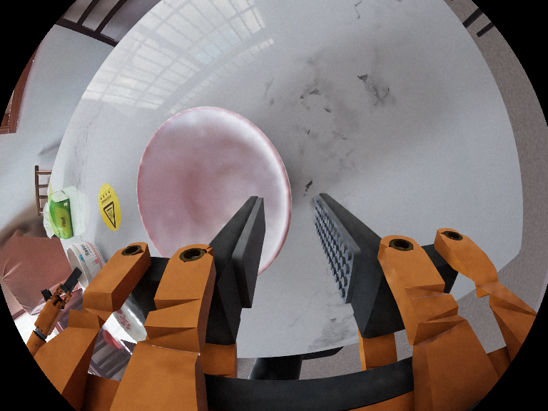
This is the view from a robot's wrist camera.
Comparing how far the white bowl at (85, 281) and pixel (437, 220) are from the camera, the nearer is pixel (437, 220).
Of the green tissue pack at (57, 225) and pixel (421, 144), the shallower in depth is pixel (421, 144).
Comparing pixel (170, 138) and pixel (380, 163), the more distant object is pixel (380, 163).
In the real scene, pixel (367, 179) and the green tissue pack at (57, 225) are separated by 76 cm, point to point.
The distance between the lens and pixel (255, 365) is 46 cm.
